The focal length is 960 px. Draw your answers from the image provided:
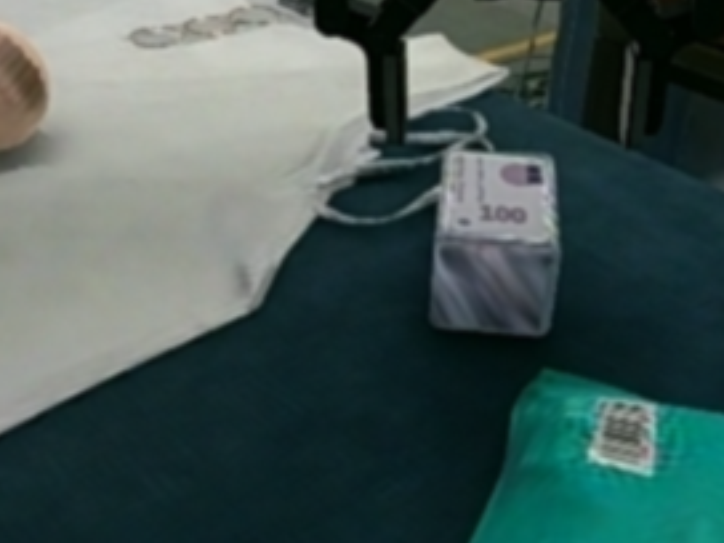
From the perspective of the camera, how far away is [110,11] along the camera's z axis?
681 mm

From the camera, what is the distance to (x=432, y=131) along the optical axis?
0.535 meters

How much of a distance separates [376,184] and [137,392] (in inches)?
7.12

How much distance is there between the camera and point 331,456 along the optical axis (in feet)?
1.065

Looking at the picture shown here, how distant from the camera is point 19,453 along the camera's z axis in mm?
324

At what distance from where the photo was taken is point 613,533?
249 millimetres

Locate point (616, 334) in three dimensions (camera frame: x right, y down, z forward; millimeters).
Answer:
(102, 25, 383)

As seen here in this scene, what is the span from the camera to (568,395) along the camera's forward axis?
1.024 feet

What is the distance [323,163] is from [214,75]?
132 millimetres

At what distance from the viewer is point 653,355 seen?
0.372 m

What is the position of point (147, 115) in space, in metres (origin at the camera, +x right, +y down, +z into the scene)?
(-0.119, -0.087, 0.539)

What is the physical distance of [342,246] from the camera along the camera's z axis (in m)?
0.434

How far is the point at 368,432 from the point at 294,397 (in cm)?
3.2

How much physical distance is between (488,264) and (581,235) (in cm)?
10.1

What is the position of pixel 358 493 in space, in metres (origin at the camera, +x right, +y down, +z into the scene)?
(-0.001, 0.071, 0.311)

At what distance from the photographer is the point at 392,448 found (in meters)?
0.328
